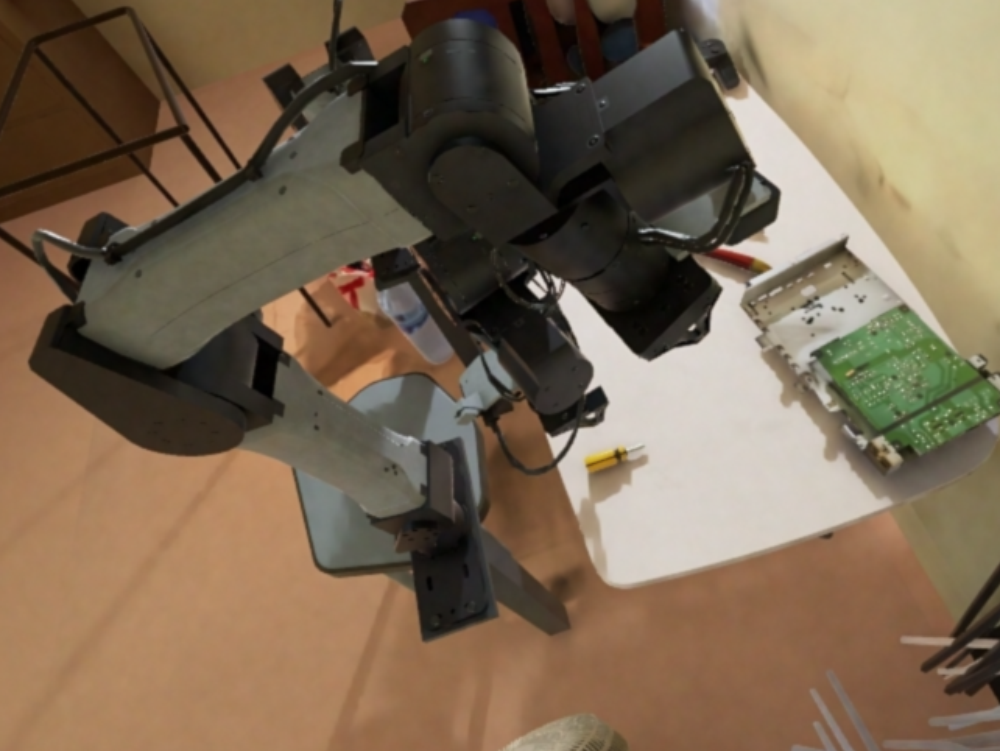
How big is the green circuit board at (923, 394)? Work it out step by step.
Physical size ≈ 14.4 cm
Opposite edges: (861, 327), (959, 433)
Apparent size = √((959 - 861)² + (433 - 327)²) = 144 px
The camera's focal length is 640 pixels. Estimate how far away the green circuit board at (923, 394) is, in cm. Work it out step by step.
Depth = focal length · physical size / apparent size = 640 · 14.4 / 144 = 64.0 cm
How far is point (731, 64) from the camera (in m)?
1.02
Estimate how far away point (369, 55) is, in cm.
55.5
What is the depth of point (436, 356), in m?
1.55
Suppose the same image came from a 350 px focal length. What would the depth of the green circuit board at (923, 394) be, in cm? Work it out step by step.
Depth = focal length · physical size / apparent size = 350 · 14.4 / 144 = 35.0 cm
